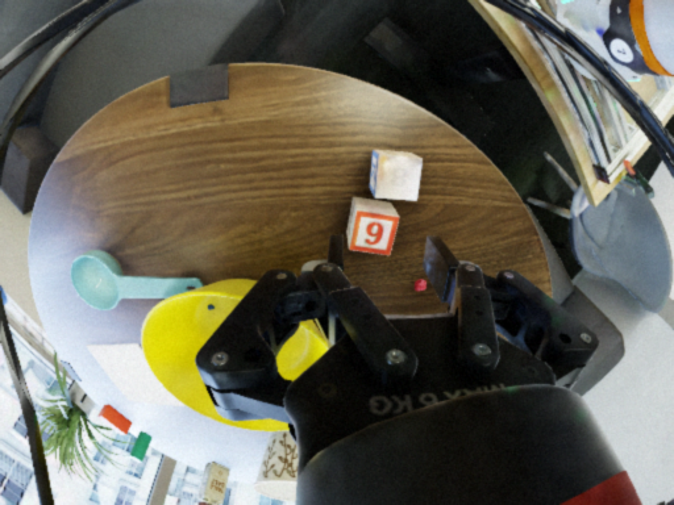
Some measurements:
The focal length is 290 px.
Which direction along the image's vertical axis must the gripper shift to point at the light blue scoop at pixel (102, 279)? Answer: down
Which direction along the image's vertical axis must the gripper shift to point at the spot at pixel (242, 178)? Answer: up
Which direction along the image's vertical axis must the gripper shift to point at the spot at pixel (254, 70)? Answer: up
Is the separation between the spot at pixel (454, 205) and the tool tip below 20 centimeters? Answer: yes
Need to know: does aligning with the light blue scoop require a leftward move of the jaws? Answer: yes
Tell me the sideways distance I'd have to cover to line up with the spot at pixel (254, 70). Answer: left 8.3 centimeters
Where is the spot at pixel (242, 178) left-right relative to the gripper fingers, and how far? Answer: left 9.7 centimeters
